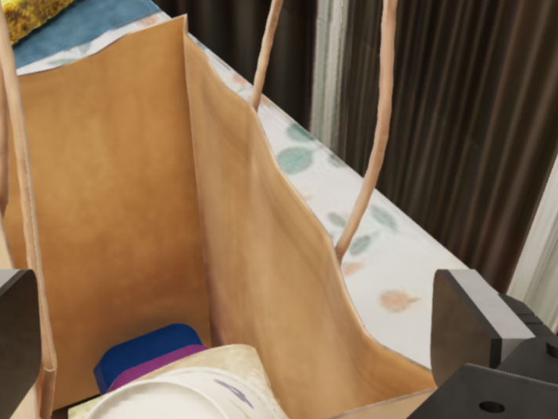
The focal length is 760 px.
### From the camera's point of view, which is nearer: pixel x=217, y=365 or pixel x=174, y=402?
pixel x=174, y=402

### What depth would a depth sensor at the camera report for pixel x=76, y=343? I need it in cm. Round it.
43

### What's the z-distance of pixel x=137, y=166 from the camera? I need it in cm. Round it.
37

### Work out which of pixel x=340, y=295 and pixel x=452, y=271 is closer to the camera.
pixel x=452, y=271

